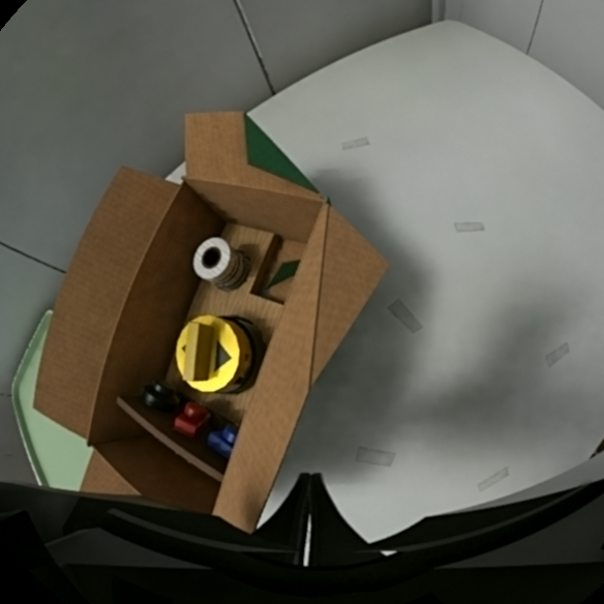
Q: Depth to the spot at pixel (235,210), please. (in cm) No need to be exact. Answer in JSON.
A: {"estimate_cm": 23}
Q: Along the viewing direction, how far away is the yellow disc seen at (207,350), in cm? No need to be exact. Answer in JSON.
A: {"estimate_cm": 19}
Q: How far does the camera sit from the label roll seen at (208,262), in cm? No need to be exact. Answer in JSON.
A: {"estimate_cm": 22}
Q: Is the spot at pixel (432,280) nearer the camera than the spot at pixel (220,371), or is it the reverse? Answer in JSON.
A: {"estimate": "spot at pixel (220,371)"}
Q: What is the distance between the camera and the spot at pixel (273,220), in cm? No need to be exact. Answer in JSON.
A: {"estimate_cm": 22}
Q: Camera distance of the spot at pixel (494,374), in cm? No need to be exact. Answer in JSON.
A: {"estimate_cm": 19}
